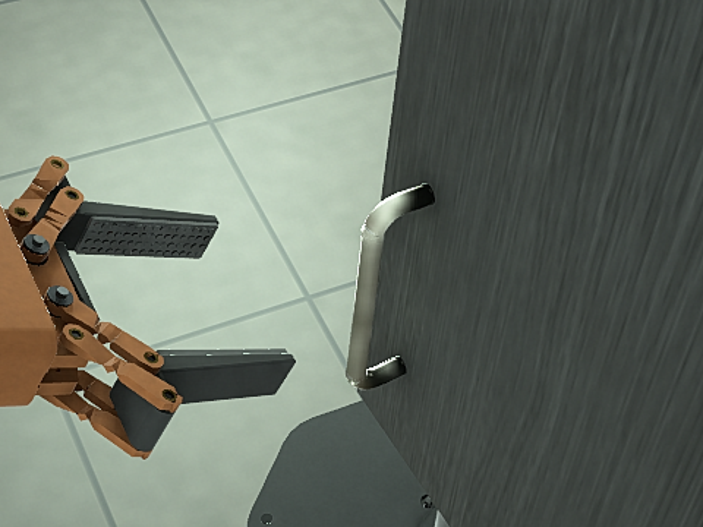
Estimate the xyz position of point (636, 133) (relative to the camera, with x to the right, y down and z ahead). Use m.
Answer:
(0.096, -0.043, 0.525)

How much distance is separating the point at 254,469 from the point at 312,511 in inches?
20.00

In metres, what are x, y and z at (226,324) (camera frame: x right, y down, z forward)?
(-0.186, 0.090, 2.338)

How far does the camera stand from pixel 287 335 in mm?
2332

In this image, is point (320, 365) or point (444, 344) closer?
point (444, 344)

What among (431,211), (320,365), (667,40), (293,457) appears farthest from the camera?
(320,365)

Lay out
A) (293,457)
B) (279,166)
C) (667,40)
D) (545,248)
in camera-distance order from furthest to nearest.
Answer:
(279,166) → (293,457) → (545,248) → (667,40)

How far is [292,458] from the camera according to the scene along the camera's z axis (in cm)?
172.2

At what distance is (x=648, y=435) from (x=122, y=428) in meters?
0.200

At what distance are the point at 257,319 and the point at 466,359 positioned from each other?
1648 mm

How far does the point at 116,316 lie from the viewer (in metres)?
2.333

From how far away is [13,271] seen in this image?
1.943 ft

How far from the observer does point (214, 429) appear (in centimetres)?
221.8

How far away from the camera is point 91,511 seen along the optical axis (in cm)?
212.1

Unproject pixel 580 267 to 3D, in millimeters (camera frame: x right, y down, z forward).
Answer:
(86, 1, 590)

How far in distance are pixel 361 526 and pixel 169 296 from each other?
781 millimetres

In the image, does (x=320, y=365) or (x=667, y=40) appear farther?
(x=320, y=365)

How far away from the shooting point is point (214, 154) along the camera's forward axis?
2558 millimetres

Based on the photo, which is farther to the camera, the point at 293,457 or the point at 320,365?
the point at 320,365

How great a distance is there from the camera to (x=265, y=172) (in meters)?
2.541

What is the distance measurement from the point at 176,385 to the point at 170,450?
1600 millimetres

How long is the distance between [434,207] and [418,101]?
50 millimetres

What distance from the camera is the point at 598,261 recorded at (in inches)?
22.71
